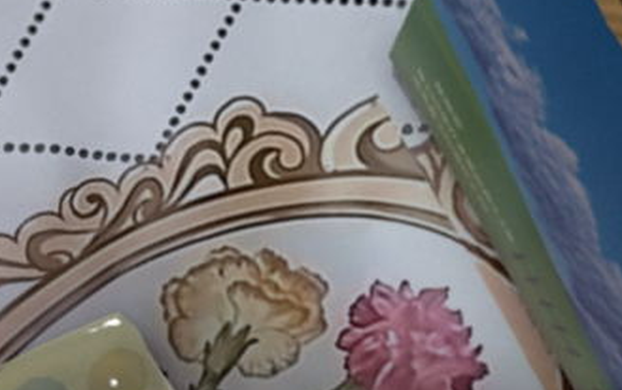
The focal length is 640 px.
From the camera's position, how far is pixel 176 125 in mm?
216

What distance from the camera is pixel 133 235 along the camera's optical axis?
0.213 m

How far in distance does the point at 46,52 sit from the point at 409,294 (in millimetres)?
145

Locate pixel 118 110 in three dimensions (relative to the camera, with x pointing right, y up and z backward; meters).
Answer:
(-0.066, 0.029, -0.216)

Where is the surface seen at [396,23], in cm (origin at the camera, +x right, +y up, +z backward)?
(2.8, 5.8, -21.6)

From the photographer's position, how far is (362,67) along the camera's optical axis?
0.217m

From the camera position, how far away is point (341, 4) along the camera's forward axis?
0.217 m

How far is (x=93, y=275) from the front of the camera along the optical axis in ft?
0.694

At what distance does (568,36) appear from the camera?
10.2cm

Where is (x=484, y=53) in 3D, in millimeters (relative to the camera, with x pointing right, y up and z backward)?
(36, 30, -135)

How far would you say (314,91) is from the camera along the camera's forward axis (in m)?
0.217

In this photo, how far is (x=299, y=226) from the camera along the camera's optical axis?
0.216 m

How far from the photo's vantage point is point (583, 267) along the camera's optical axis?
0.471 feet
